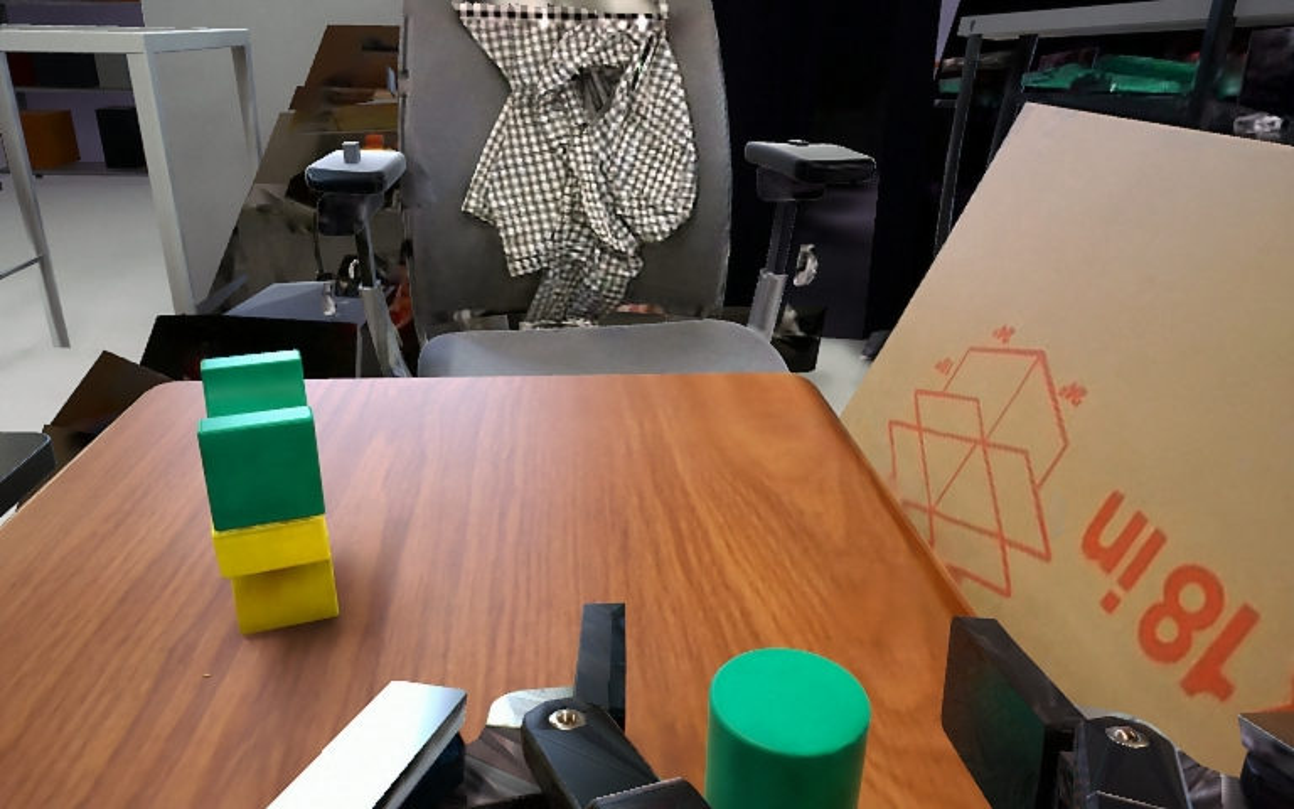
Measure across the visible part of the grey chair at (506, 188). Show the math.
Actual size ~ 59.2 cm
Edges: (313, 188), (825, 188)
Apparent size = 825 - 313 = 512 px
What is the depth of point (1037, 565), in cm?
34.9
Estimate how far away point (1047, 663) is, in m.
0.33
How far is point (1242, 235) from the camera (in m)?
0.32
